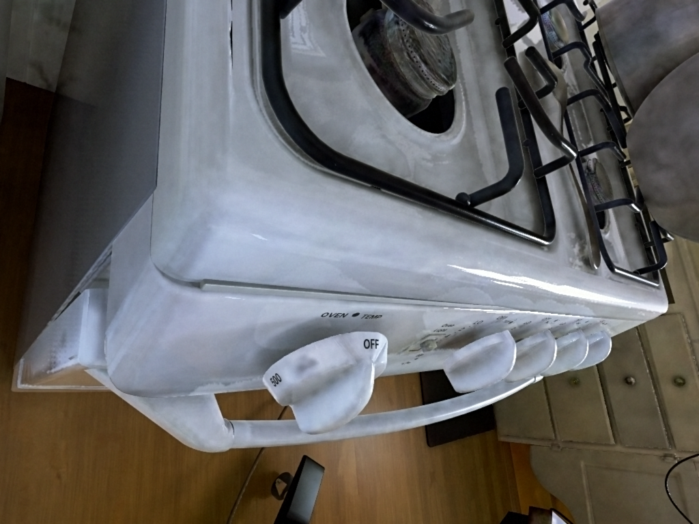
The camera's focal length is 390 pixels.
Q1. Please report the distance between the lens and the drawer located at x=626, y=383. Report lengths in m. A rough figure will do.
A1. Approx. 1.43 meters.

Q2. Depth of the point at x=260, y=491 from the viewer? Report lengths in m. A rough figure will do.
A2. Approx. 1.01 meters.

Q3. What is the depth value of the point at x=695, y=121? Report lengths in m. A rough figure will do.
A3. Approx. 0.32 meters.

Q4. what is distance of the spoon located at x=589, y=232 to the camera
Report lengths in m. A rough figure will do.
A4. Approx. 0.29 meters.

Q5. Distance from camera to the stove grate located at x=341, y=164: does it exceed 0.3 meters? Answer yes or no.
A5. No.

